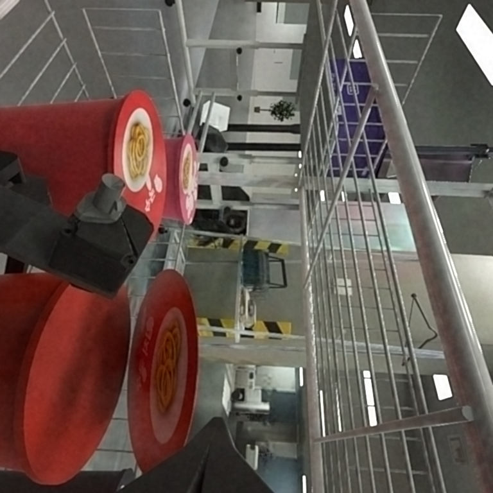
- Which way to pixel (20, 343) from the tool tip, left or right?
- Confirmed: left.
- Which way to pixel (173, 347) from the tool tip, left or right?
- Confirmed: left.
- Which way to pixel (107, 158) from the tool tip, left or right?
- Confirmed: left.
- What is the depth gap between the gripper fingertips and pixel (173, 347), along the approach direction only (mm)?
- I'd say 42 millimeters.
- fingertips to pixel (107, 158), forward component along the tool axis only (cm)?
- 7.9 centimeters along the approach axis.
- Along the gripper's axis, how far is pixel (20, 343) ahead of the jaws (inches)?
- Looks like 0.3 inches.
